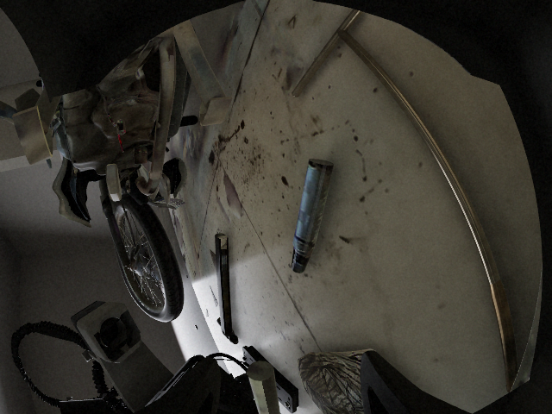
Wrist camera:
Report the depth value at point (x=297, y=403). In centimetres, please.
Around 37.4 cm.
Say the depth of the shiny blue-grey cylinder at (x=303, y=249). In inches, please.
Around 10.6 in.
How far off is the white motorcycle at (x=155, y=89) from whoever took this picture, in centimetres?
Around 35.7 cm.
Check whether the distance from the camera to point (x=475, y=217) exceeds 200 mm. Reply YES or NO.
NO.
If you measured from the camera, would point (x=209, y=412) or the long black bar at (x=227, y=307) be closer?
Point (x=209, y=412).
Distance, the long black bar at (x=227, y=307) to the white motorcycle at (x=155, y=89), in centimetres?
Around 51.1 cm.
